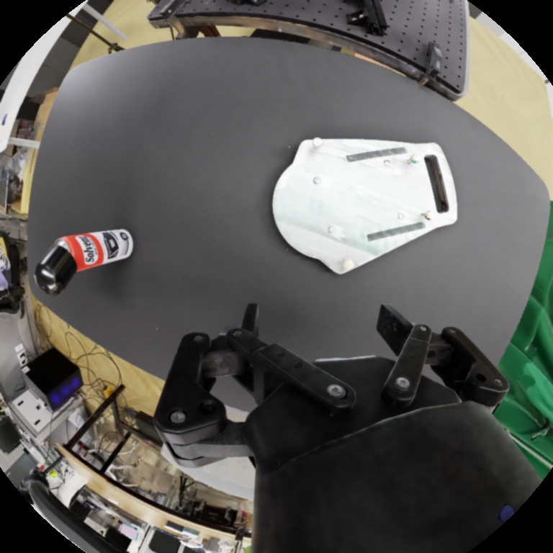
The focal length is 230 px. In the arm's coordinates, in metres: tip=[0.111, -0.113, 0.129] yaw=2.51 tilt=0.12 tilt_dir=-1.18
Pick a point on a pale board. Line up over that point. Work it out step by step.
Pale board: at (339, 214)
Spot straight below the gripper: (308, 265)
Error right in the image ≈ 0.037 m
Error up in the image ≈ 0.074 m
Image right, in the arm's axes = (cos(yaw), sin(yaw)) = (cos(2.51), sin(2.51)) = (-0.807, 0.590)
Image up, in the arm's axes = (-sin(yaw), cos(yaw)) = (-0.590, -0.807)
Move = error right · image right + error up · image up = 0.037 · (-0.807, 0.590) + 0.074 · (-0.590, -0.807) = (-0.074, -0.038) m
New position = tip + move = (0.111, -0.113) + (-0.074, -0.038) = (0.037, -0.151) m
Length of the move = √((-0.074)² + (-0.038)²) = 0.083 m
Already lined up (within 0.02 m)? 0.083 ≥ 0.02, so no
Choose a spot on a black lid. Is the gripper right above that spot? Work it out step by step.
Black lid: at (47, 274)
Spot straight below the gripper: (308, 265)
Error right in the image ≈ -0.299 m
Error up in the image ≈ 0.017 m (as if seen from straight overhead; perspective puts the point's pixel below the landing spot)
Image right, in the arm's axes = (cos(yaw), sin(yaw)) = (cos(2.51), sin(2.51)) = (-0.807, 0.590)
Image up, in the arm's axes = (-sin(yaw), cos(yaw)) = (-0.590, -0.807)
Move = error right · image right + error up · image up = -0.299 · (-0.807, 0.590) + 0.017 · (-0.590, -0.807) = (0.231, -0.190) m
New position = tip + move = (0.111, -0.113) + (0.231, -0.190) = (0.342, -0.303) m
Length of the move = √(0.231² + (-0.190)²) = 0.299 m
Lined up (within 0.02 m)? 0.299 ≥ 0.02, so no
